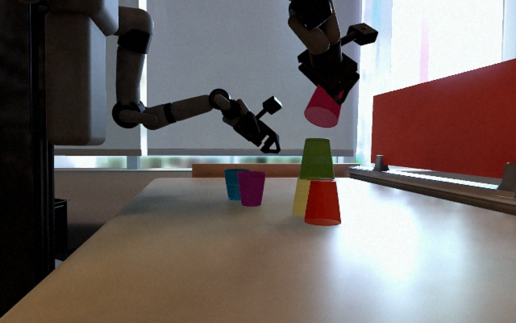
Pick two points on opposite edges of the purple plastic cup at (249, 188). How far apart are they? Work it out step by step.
Actual span ≈ 6.2 cm
Edge pixels: (239, 188), (263, 188)
Apparent span = 263 - 239 = 24 px
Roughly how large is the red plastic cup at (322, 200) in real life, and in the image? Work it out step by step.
Actual span ≈ 9.1 cm
Edge pixels: (322, 180), (322, 225)
Apparent span = 225 - 180 = 45 px
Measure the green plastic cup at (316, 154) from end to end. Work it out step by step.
Actual span ≈ 8.8 cm
Edge pixels: (316, 138), (316, 180)
Apparent span = 180 - 138 = 42 px
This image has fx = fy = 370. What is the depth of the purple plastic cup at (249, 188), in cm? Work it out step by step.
Distance from the camera = focal length · actual span / apparent span = 370 · 6.2 / 24 = 95.6 cm
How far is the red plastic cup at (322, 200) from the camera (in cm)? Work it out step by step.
Distance from the camera = focal length · actual span / apparent span = 370 · 9.1 / 45 = 74.8 cm
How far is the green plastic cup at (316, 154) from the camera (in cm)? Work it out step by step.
Distance from the camera = focal length · actual span / apparent span = 370 · 8.8 / 42 = 77.5 cm
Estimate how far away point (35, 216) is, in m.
0.834
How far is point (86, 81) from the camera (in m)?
0.805
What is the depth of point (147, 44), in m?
1.072
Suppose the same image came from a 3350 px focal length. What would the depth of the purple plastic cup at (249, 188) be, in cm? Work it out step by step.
Distance from the camera = focal length · actual span / apparent span = 3350 · 6.2 / 24 = 865.4 cm
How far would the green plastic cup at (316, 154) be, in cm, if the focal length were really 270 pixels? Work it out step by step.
Distance from the camera = focal length · actual span / apparent span = 270 · 8.8 / 42 = 56.6 cm
